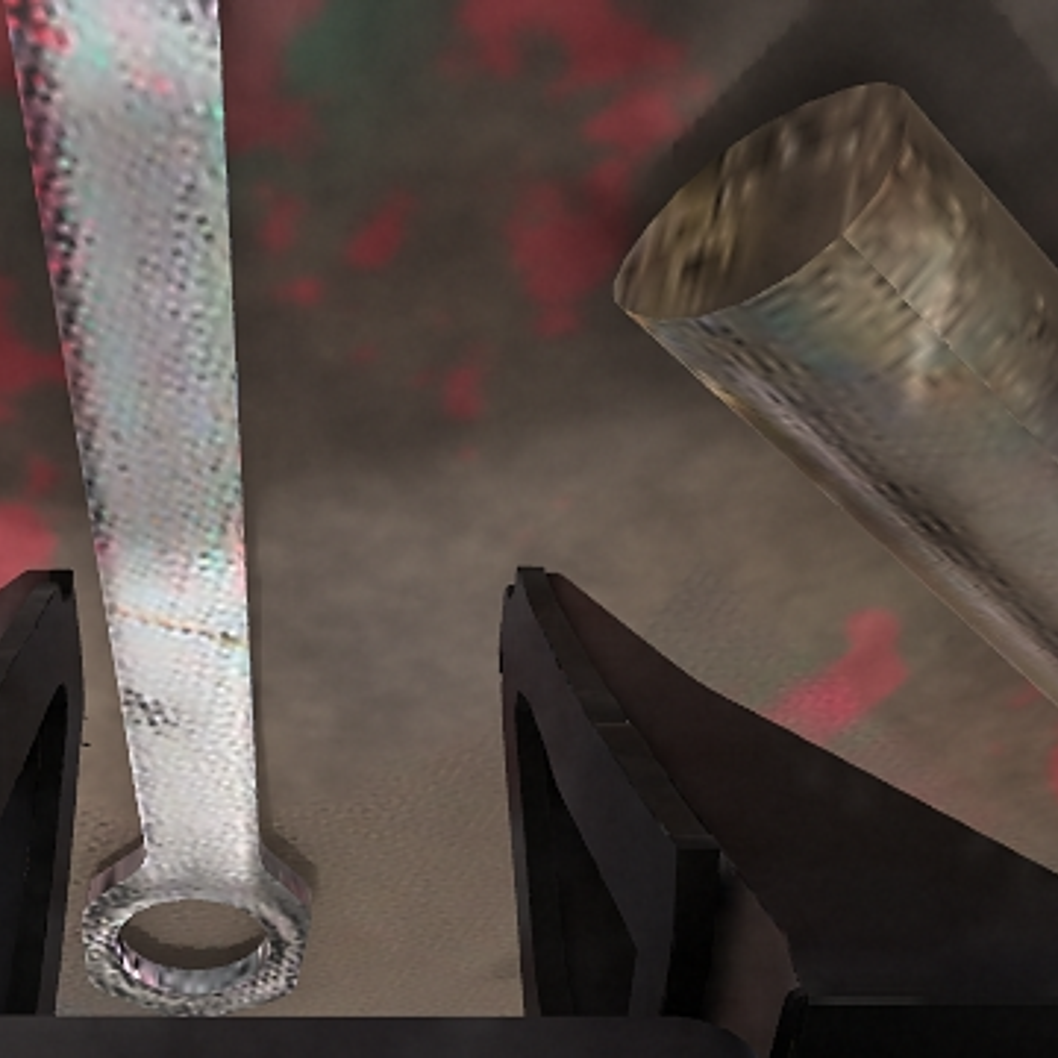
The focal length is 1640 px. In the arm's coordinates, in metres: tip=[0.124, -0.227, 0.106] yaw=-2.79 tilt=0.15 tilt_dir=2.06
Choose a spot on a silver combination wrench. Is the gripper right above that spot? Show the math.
Silver combination wrench: at (180, 562)
Going straight down, the gripper lands at: (283, 204)
Error right in the picture: about -0.016 m
Error up in the picture: about -0.059 m
Picture right, in the arm's axes = (cos(yaw), sin(yaw)) = (cos(-2.79), sin(-2.79)) = (-0.939, -0.344)
Picture up, in the arm's axes = (-sin(yaw), cos(yaw)) = (0.344, -0.939)
Move = error right * picture right + error up * picture up = -0.016 * (-0.939, -0.344) + (-0.059) * (0.344, -0.939) = (-0.005, 0.061) m
Target = tip + move = (0.124, -0.227) + (-0.005, 0.061) = (0.119, -0.166) m
Length of the move = sqrt((-0.005)^2 + 0.061^2) = 0.061 m
Lined up (within 0.02 m)? 0.061 >= 0.02, so no
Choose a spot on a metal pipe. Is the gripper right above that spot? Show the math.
Metal pipe: at (968, 368)
Going straight down, the gripper lands at: (283, 204)
Error right in the picture: about 0.081 m
Error up in the picture: about -0.005 m
Picture right, in the arm's axes = (cos(yaw), sin(yaw)) = (cos(-2.79), sin(-2.79)) = (-0.939, -0.344)
Picture up, in the arm's axes = (-sin(yaw), cos(yaw)) = (0.344, -0.939)
Move = error right * picture right + error up * picture up = 0.081 * (-0.939, -0.344) + (-0.005) * (0.344, -0.939) = (-0.078, -0.023) m
Target = tip + move = (0.124, -0.227) + (-0.078, -0.023) = (0.046, -0.250) m
Length of the move = sqrt((-0.078)^2 + (-0.023)^2) = 0.081 m
Lined up (within 0.02 m)? 0.081 >= 0.02, so no
